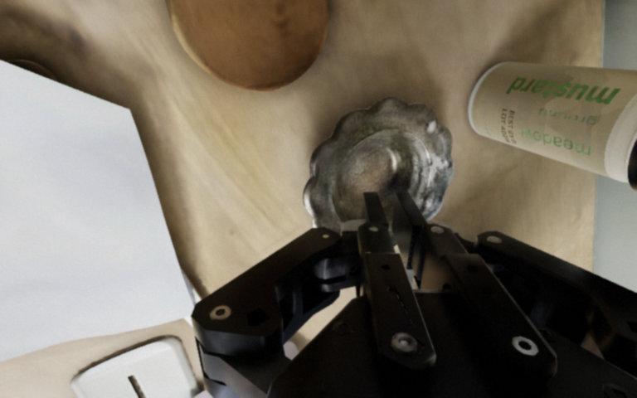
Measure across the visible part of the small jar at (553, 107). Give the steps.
Real size ≈ 4.8 cm
Edges: (550, 158), (556, 64)
Apparent size = √((556 - 550)² + (158 - 64)²) = 94 px
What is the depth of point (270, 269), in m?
0.10
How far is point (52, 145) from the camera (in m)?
0.13
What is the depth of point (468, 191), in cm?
23.8
